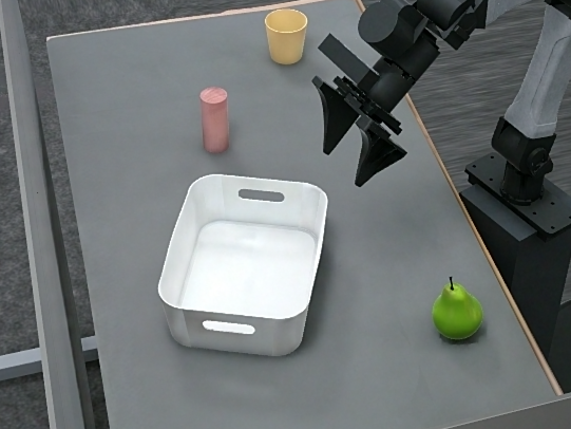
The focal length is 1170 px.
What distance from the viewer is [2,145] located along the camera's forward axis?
3.23 metres

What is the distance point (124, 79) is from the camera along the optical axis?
2.12 metres

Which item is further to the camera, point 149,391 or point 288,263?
point 288,263

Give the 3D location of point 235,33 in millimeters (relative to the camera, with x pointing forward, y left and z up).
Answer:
(2225, 94, 342)

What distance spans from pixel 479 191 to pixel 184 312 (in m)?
0.57

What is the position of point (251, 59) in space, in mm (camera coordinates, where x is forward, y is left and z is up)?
(2162, 62, 284)

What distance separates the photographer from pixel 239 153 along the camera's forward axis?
196.4 cm

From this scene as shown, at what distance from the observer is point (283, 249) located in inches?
70.57

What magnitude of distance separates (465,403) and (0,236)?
66.72 inches

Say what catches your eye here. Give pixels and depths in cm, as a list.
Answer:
- yellow container [292,28]: 216.5 cm
- green pear [448,310]: 162.1 cm
- pink cylinder [210,120]: 191.9 cm
- white box [211,261]: 177.5 cm

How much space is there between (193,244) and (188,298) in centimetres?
10.4

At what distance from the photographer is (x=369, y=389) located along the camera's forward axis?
62.83 inches

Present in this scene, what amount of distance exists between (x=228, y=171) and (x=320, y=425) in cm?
53.3

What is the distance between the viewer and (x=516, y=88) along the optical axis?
341.2cm

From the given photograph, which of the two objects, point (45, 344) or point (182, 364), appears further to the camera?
point (182, 364)

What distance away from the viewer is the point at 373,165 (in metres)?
1.55

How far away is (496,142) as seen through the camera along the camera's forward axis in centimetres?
179.0
